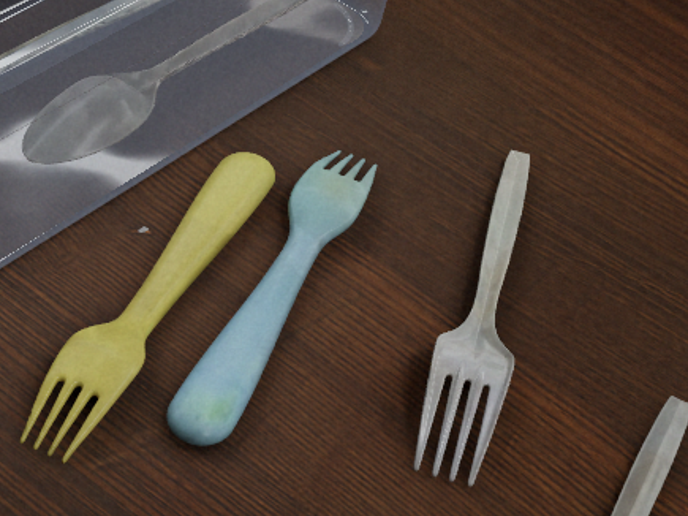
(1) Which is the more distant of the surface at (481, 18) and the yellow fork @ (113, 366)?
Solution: the surface at (481, 18)
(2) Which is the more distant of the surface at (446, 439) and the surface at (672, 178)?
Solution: the surface at (672, 178)
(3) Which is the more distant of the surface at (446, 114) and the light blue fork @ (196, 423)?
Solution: the surface at (446, 114)
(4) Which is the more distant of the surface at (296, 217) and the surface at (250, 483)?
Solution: the surface at (296, 217)
